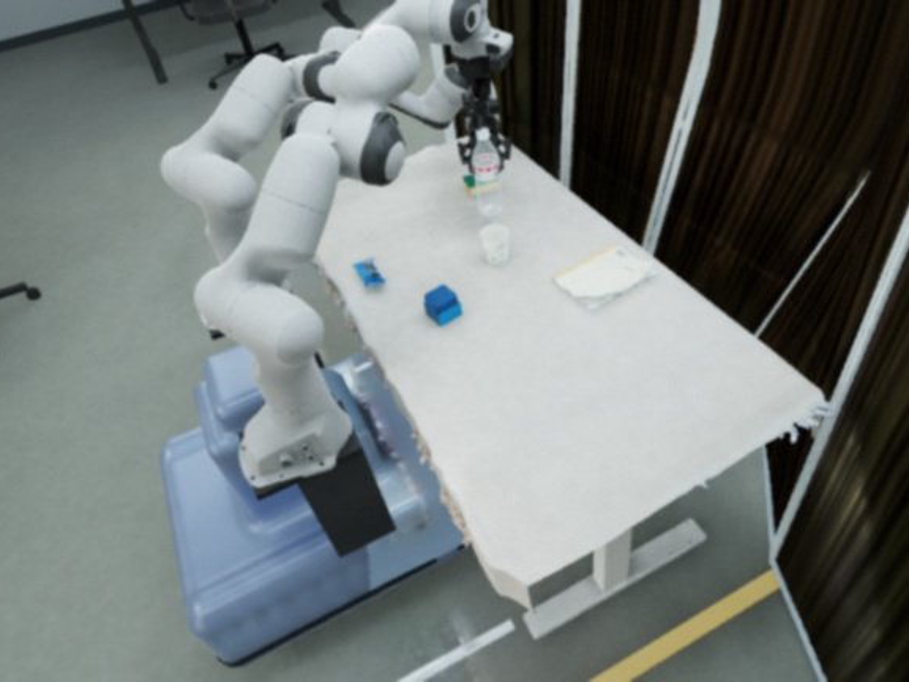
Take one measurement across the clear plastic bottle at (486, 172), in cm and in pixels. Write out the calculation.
Physical size ≈ 19.6 cm
Edges: (483, 140), (491, 216)
Size in pixels = √((491 − 483)² + (216 − 140)²) = 76 px
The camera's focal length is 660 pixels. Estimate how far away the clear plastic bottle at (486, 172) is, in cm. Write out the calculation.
Distance = focal length × physical size ÷ size in pixels = 660 × 19.6 ÷ 76 = 170.2 cm
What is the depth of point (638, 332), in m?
1.431
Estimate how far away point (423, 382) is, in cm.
139.4
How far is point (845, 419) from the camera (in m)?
1.287
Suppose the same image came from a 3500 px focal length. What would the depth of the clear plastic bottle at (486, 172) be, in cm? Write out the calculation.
Distance = focal length × physical size ÷ size in pixels = 3500 × 19.6 ÷ 76 = 902.6 cm
